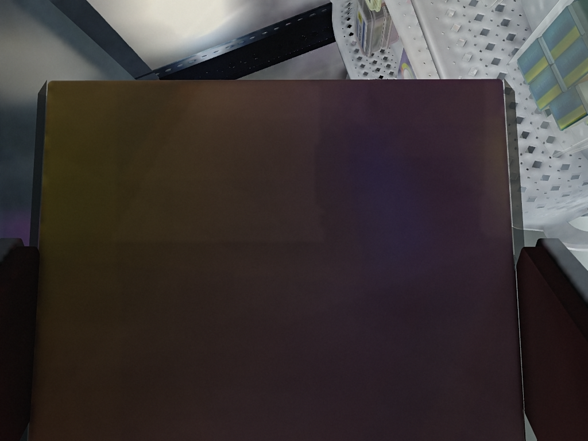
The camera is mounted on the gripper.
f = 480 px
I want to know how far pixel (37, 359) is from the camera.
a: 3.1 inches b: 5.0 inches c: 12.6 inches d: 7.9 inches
a: 3.1 inches
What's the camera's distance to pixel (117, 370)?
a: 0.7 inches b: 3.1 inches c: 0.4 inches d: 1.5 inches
b: 3.1 inches
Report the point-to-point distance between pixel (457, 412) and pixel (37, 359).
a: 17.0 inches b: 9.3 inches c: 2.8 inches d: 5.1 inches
c: 2.8 inches
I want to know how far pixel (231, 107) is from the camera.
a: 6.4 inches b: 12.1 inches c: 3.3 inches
c: 3.3 inches
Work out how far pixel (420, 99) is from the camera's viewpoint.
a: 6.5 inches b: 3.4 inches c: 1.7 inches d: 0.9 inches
b: 3.4 inches
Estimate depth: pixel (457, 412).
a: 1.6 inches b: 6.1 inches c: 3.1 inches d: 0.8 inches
c: 3.1 inches
